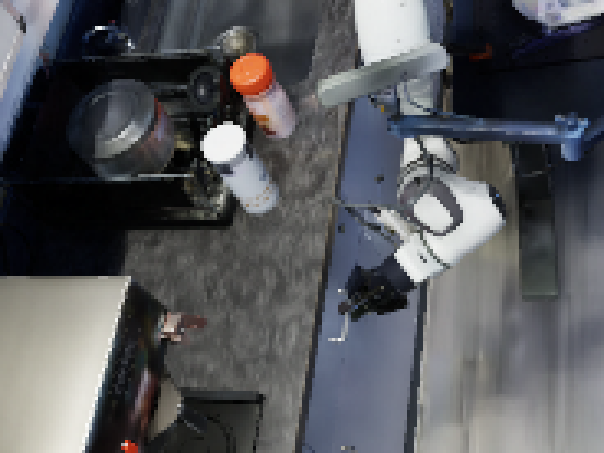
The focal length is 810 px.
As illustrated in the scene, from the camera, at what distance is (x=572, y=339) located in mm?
2066

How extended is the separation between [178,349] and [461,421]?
0.939 meters

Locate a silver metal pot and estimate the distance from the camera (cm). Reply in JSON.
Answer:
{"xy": [129, 116], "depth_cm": 140.5}

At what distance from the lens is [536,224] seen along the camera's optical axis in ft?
7.052

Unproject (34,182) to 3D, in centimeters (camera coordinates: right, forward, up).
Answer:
(-49.2, 154.5, 7.9)

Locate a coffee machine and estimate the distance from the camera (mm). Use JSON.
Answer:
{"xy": [31, 356], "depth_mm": 940}

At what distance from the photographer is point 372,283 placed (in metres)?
1.415

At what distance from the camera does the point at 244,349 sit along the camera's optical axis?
137.2 cm

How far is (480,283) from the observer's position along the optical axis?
2229mm

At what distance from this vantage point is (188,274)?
148.9cm

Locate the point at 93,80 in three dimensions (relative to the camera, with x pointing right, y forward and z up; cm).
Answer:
(-41.2, 167.1, 28.8)

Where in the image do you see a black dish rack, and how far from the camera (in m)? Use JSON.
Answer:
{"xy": [169, 205], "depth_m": 1.476}

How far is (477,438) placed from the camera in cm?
201.9

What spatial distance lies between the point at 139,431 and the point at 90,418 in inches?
3.82

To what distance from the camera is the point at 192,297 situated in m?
1.461
